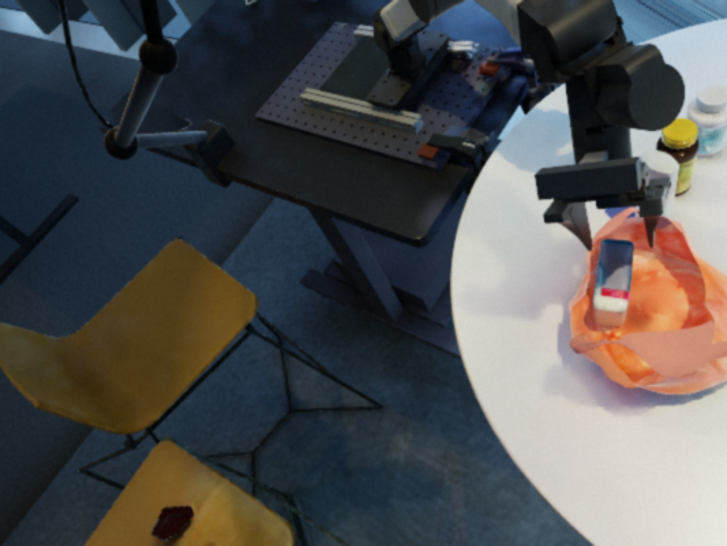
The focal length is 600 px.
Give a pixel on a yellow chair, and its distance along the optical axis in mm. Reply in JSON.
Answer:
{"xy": [154, 481], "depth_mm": 1255}

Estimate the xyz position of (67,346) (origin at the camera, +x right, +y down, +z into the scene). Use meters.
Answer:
(-0.736, 0.182, 1.523)

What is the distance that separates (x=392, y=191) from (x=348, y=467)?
113.9 centimetres

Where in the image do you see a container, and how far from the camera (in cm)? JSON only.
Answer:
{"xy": [613, 313], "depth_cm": 69.6}

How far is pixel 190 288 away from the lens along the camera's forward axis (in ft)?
5.014

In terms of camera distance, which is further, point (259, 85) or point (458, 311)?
point (259, 85)

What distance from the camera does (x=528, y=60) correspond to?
1.038 m

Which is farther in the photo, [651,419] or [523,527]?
[523,527]

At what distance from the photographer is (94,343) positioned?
60.40 inches

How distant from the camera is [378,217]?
1.019 metres

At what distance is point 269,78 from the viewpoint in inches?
52.94

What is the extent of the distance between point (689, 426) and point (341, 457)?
1400mm

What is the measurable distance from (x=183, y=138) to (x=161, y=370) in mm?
580

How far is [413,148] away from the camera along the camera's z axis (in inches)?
41.82

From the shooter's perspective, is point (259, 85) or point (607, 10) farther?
point (259, 85)

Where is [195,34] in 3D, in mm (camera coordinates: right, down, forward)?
(-429, -610, 1555)

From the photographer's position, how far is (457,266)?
33.78 inches

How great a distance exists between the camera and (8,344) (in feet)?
4.432

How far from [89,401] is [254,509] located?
47.8 centimetres
